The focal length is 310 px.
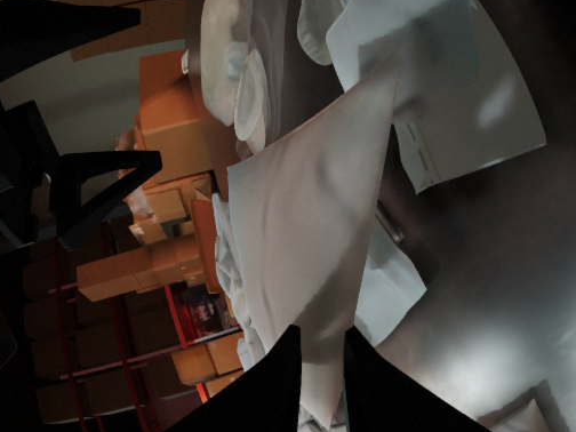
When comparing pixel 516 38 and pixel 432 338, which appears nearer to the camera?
pixel 516 38

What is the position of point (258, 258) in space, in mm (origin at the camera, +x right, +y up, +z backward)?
(-11, -16, -117)

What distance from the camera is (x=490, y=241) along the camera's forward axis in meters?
0.166

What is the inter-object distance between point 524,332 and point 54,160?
32.6 cm

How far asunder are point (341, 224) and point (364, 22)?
146mm

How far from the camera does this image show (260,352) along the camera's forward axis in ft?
1.424

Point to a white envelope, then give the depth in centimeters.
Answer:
[311,185], 8.0 centimeters

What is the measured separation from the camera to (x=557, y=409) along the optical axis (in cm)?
11.8

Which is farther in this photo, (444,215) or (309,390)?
(444,215)

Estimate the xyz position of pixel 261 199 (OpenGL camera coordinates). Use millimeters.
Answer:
(-10, 6, -109)

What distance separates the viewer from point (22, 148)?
13.2 cm

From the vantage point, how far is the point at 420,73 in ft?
0.441

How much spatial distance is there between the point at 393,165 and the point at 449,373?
0.194 m

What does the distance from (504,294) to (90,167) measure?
0.284 meters

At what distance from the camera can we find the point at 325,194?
7.7cm

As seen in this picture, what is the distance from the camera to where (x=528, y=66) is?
0.112 m

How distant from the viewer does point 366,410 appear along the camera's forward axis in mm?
58

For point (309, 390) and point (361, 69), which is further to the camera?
point (361, 69)
